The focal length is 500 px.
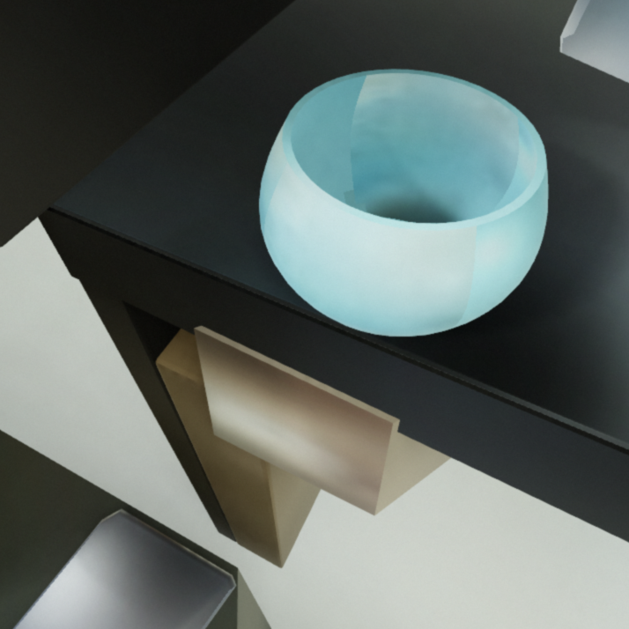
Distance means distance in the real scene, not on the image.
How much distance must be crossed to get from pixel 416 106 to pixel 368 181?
1.62 inches

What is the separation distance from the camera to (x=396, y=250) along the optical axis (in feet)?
0.505

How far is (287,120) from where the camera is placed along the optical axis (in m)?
0.181

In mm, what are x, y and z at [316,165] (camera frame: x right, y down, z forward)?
(1, -69, 233)

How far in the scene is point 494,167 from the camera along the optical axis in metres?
0.220

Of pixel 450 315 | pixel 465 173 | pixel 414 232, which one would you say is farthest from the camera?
pixel 465 173

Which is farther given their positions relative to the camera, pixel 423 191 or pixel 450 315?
pixel 423 191

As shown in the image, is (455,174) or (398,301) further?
(455,174)

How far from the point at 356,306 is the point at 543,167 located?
0.077m

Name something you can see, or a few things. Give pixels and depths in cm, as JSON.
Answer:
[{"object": "light blue tub", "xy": [347, 169], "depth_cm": 24.2}]

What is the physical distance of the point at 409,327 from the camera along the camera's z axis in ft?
0.575

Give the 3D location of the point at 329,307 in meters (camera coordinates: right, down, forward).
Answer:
(0.005, -0.003, 0.178)

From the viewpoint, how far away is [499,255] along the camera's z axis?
161 mm

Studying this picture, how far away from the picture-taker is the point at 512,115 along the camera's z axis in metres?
0.189

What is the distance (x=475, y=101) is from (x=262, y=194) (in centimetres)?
9.4

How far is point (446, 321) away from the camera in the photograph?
17.3cm

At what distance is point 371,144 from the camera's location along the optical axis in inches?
9.38

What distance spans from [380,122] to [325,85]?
0.043 metres
